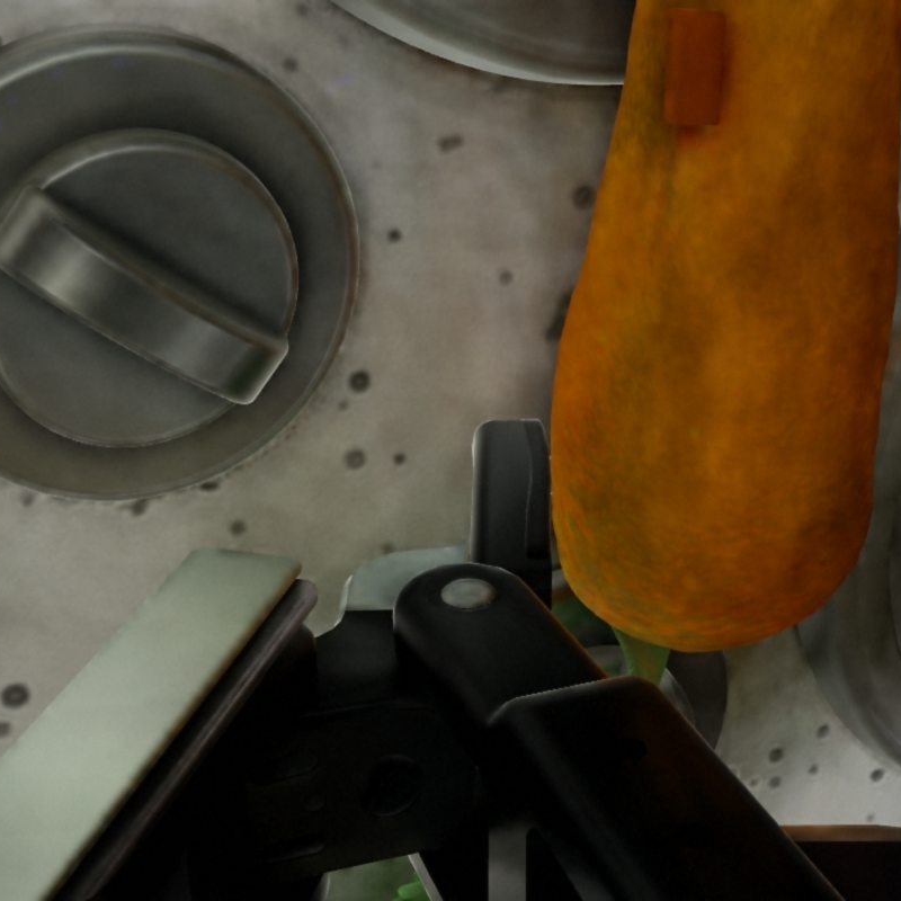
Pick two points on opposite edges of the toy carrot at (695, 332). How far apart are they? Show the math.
Real span ≈ 3.7 cm
Opposite edges: (565, 318), (888, 354)
Span in the image = √((888 - 565)² + (354 - 318)²) = 325 px
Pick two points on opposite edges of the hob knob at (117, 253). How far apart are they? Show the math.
Real span ≈ 3.4 cm
Opposite edges: (65, 145), (202, 425)
Span in the image = √((202 - 65)² + (425 - 145)²) = 312 px
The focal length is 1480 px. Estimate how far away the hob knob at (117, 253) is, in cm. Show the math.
Depth = focal length × real span / span in the image = 1480 × 3.4 / 312 = 16.1 cm
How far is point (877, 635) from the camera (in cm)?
22.6
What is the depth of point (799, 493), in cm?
16.3
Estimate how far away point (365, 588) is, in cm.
13.4
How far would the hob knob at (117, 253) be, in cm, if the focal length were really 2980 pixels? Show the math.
Depth = focal length × real span / span in the image = 2980 × 3.4 / 312 = 32.5 cm
